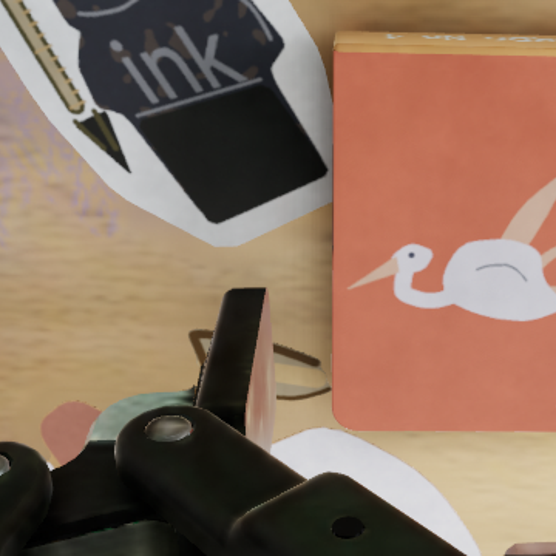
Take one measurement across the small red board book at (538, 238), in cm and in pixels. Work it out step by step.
Actual size ≈ 7.3 cm
Edge pixels: (536, 432), (542, 35)
Apparent size = √((542 - 536)² + (432 - 35)²) = 397 px
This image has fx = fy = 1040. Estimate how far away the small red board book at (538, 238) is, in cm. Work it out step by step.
Depth = focal length × actual size / apparent size = 1040 × 7.3 / 397 = 19.1 cm
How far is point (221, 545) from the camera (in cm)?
9.8
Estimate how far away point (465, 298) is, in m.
0.186
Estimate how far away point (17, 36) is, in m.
0.178
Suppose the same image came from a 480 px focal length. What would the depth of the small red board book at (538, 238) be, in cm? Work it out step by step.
Depth = focal length × actual size / apparent size = 480 × 7.3 / 397 = 8.8 cm
